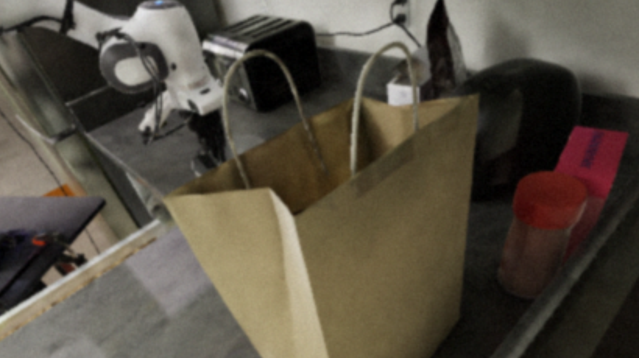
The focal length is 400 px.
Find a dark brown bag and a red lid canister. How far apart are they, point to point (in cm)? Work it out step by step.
Dark brown bag: pixel (444, 35), depth ≈ 71.7 cm
Red lid canister: pixel (546, 234), depth ≈ 48.1 cm
Gap in the image plane ≈ 36.3 cm
Depth gap = 71.7 - 48.1 = 23.6 cm
Straight-line distance = sqrt(gap in the image plane^2 + depth gap^2) = sqrt(36.3^2 + 23.6^2) = 43.3 cm
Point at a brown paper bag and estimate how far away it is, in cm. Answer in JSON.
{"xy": [387, 209], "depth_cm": 33.7}
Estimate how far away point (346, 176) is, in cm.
47.4
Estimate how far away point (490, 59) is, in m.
0.853
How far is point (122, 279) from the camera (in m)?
0.754
